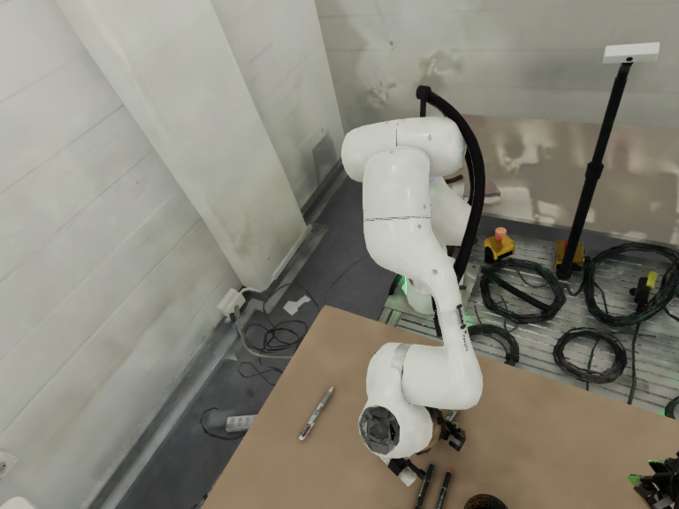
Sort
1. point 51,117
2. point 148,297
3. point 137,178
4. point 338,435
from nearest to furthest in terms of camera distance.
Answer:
point 338,435
point 51,117
point 137,178
point 148,297

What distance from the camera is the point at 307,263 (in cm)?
257.3

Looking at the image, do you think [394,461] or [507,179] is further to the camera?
[507,179]

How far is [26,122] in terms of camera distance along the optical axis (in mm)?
1334

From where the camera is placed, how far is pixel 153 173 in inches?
70.32

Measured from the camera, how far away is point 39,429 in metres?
1.579

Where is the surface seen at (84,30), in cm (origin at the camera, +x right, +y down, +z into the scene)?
(-84.7, -74.4, 137.7)

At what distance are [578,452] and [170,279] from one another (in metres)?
1.756

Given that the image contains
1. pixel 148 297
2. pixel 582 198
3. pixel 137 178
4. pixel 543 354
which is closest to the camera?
pixel 582 198

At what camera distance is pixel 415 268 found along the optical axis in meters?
0.635

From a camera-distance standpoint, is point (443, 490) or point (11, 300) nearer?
point (443, 490)

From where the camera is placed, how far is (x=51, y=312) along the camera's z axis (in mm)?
1530

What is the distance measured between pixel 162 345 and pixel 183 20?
143.8 cm

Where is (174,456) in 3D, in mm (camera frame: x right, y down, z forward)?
(-765, 937, 1925)

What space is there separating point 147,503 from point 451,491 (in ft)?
5.147

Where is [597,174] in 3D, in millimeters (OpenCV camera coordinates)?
(604, -188, 973)

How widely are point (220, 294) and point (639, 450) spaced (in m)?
1.975

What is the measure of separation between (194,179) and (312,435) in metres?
1.271

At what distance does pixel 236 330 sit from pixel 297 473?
148.8 centimetres

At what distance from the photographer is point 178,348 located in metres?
2.129

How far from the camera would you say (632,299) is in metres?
1.175

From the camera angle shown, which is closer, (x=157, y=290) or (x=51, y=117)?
(x=51, y=117)

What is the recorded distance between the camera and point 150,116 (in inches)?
62.55
